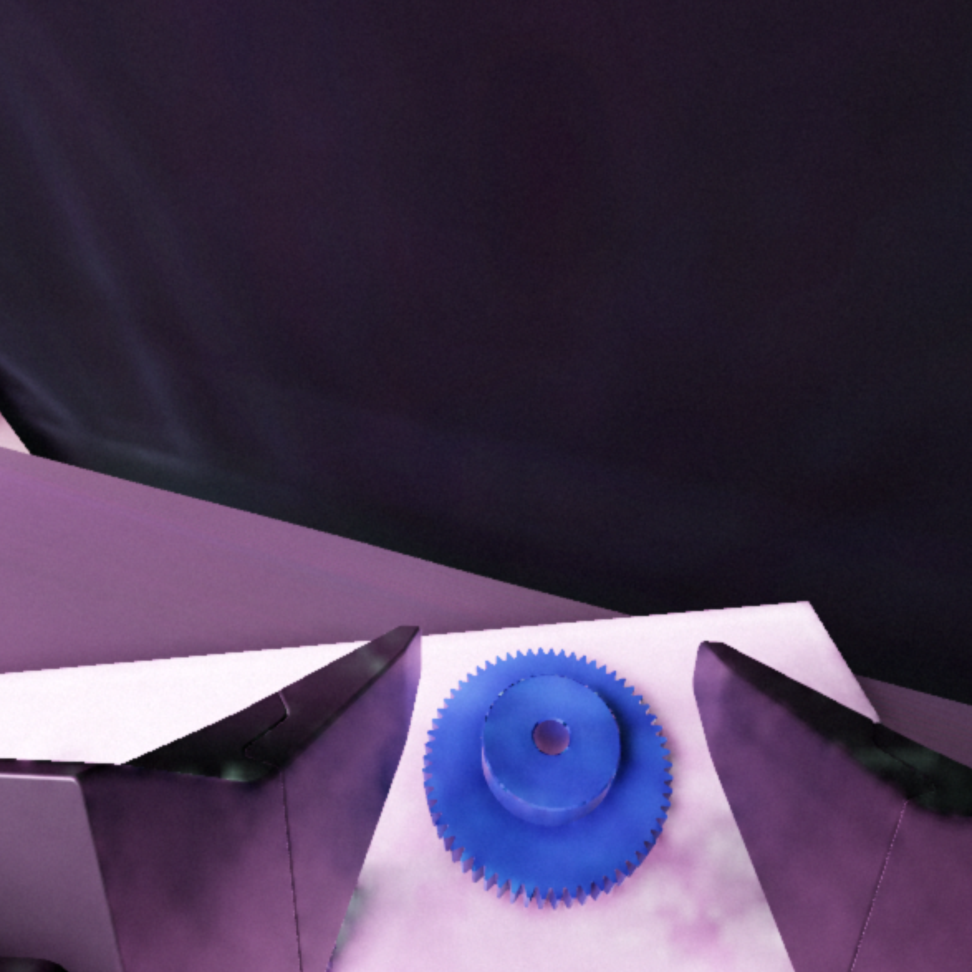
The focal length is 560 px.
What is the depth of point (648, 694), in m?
0.164
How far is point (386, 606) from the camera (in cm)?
18.9
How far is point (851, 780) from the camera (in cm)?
6.3
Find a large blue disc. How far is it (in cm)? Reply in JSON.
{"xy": [537, 823], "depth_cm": 12.9}
